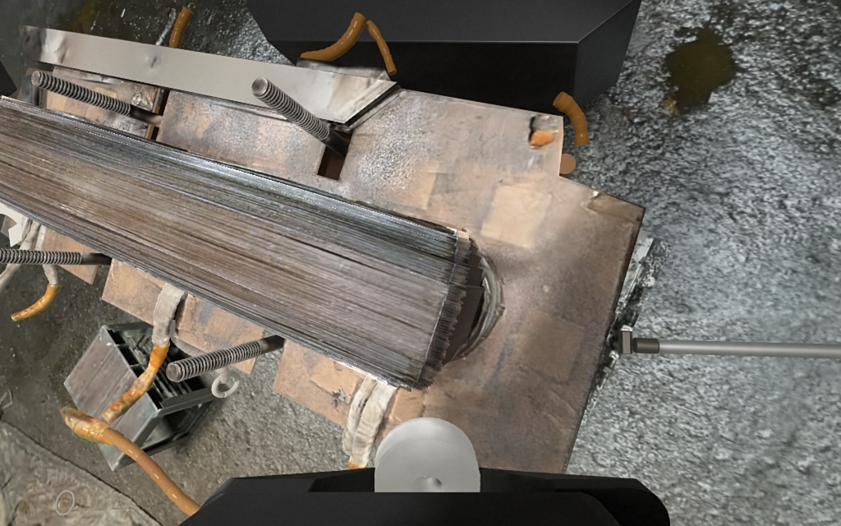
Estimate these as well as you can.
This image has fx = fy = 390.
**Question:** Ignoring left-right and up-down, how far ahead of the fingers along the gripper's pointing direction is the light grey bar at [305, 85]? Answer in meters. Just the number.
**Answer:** 0.134

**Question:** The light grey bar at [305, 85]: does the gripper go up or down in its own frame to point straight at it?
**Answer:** up

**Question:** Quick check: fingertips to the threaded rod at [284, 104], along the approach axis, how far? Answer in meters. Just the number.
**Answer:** 0.070

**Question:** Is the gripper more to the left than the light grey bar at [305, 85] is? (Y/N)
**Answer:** N.

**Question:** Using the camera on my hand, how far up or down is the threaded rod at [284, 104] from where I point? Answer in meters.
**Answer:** 0.176 up

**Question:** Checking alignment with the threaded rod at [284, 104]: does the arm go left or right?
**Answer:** left

